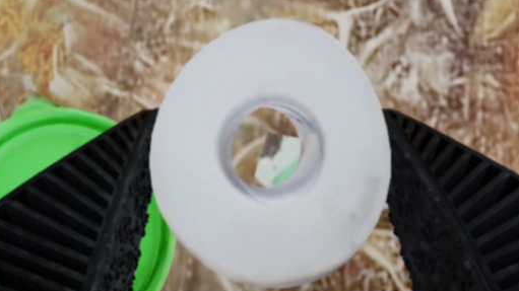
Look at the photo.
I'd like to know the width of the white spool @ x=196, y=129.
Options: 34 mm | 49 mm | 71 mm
49 mm
